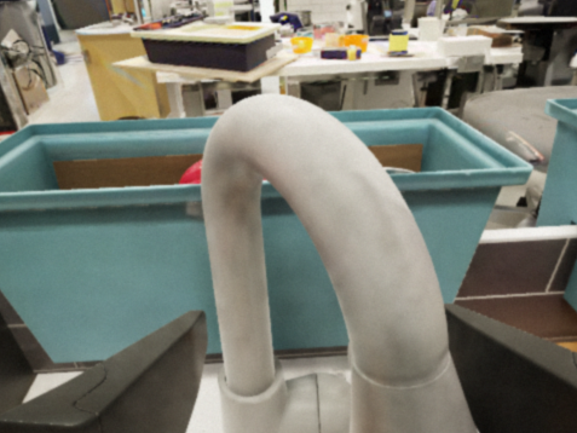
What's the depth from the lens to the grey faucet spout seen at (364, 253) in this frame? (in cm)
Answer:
6.8
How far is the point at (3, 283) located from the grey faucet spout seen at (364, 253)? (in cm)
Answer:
20.0
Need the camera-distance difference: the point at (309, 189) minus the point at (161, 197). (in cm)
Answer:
-9.0
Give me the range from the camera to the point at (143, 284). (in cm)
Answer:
19.9
